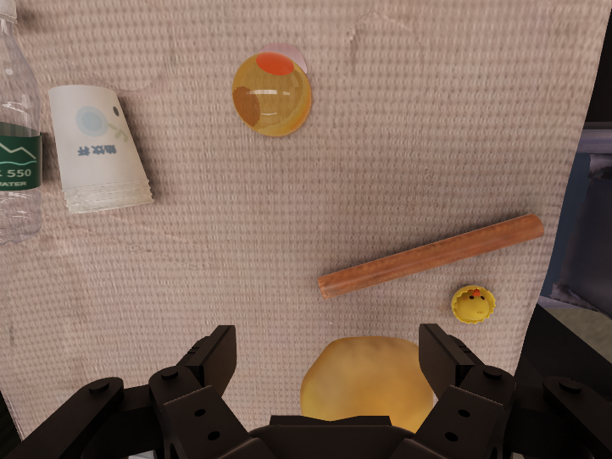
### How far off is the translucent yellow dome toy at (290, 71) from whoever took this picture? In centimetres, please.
23.7

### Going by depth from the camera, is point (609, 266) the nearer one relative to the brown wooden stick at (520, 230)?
nope

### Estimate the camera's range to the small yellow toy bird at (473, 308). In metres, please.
0.318

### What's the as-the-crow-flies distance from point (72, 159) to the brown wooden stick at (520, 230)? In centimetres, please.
42.1

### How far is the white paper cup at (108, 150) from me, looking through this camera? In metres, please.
0.263

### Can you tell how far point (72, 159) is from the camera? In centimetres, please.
25.5

